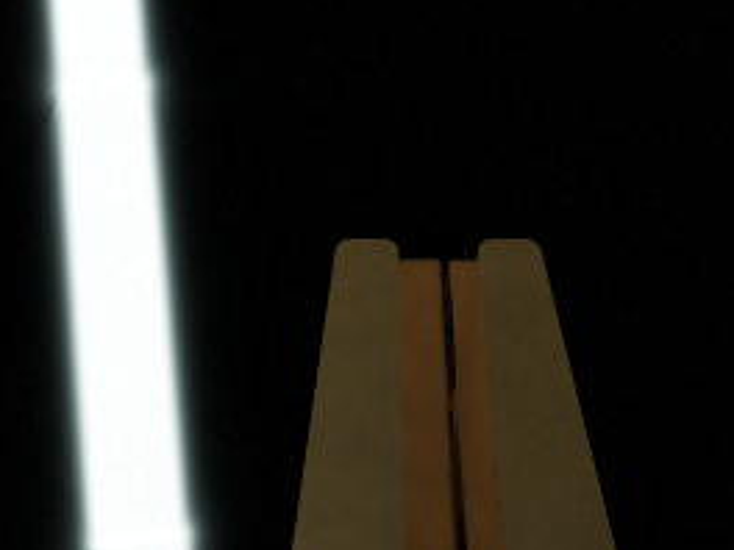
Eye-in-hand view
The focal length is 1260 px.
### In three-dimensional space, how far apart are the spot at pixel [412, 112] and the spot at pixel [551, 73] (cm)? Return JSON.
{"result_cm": 1.2}

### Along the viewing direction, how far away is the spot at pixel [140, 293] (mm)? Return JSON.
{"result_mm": 102}

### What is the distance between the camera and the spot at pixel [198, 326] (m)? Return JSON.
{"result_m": 0.101}

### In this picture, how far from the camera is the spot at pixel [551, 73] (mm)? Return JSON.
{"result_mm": 105}

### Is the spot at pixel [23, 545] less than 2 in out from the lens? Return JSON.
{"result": false}

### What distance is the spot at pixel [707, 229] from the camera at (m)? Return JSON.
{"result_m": 0.102}

